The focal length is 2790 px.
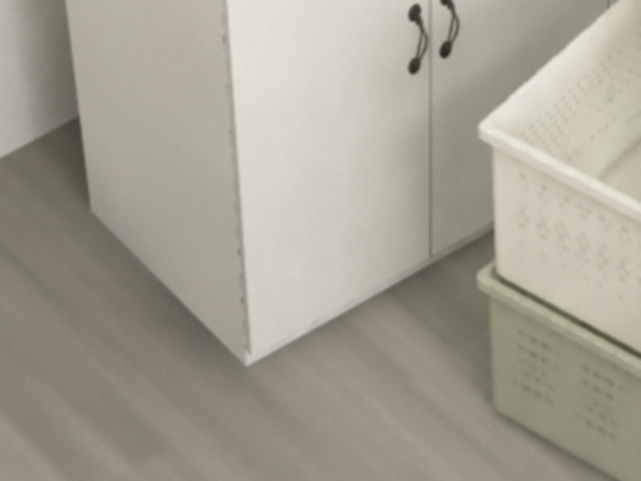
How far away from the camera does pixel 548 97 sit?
4.33 meters

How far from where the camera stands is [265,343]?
4736 mm

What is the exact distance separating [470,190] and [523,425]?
1.481 feet

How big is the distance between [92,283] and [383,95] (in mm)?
701

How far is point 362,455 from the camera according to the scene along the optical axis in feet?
15.15

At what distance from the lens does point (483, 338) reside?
4.80 meters

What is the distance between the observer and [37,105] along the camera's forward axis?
202.54 inches

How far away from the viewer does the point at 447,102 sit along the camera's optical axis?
4.66 m

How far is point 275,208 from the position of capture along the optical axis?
4.54 meters

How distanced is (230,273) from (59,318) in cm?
38.5

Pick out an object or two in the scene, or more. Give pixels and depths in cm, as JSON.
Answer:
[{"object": "white perforated basket", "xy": [636, 228], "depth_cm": 413.8}]

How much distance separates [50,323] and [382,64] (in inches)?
31.34

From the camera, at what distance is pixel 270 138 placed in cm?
443.1

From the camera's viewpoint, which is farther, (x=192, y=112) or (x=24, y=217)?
(x=24, y=217)

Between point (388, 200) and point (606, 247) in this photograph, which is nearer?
point (606, 247)

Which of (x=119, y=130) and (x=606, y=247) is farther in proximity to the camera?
(x=119, y=130)

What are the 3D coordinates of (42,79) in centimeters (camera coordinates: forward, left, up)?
(511.3, 50.8, 29.5)

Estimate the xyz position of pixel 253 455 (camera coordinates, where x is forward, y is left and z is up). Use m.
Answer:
(4.626, 0.110, -0.356)
